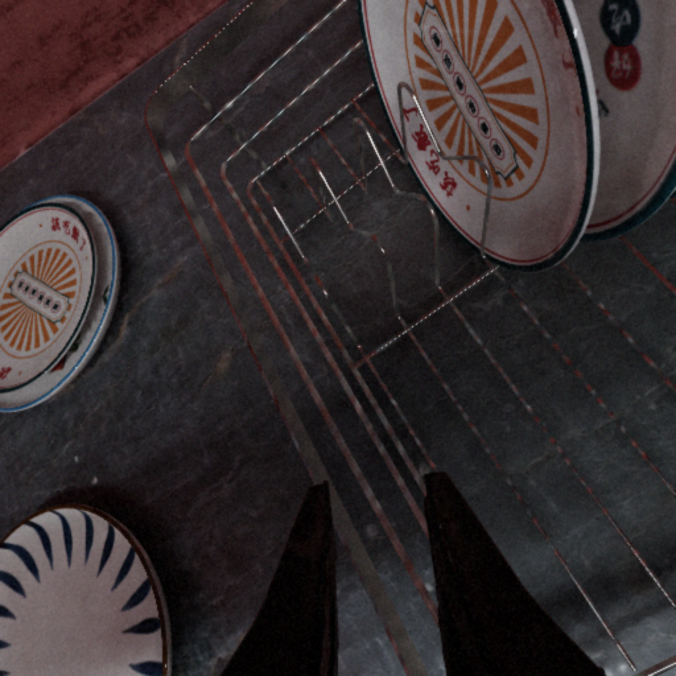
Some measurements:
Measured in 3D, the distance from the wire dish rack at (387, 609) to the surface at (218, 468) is 19.6 centimetres.
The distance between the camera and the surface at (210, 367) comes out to 36.5 centimetres.
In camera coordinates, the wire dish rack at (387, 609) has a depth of 17.5 centimetres.
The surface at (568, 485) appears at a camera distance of 25.5 centimetres.
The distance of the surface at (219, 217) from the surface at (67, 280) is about 22.5 centimetres.
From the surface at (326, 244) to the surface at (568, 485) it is 21.9 centimetres.
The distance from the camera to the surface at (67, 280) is 43.1 centimetres.
